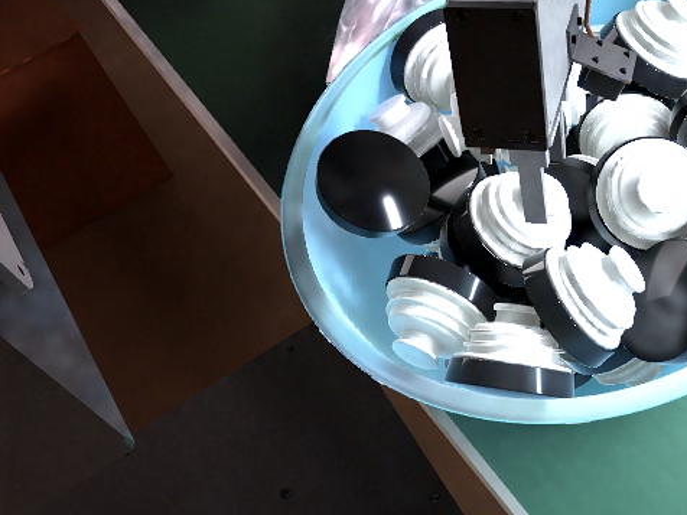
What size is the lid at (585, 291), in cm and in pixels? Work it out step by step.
True size: about 6.8 cm
Edge pixels: (543, 249), (624, 330)
Size in the image = sqrt((624 - 543)^2 + (330 - 249)^2) = 115 px
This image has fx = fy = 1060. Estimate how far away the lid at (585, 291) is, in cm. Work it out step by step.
Distance = focal length * true size / size in the image = 1060 * 6.8 / 115 = 62.7 cm
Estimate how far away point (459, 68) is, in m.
0.51
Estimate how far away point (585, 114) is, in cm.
74.8
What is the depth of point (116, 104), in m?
1.61
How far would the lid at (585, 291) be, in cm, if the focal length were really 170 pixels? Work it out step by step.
Distance = focal length * true size / size in the image = 170 * 6.8 / 115 = 10.1 cm
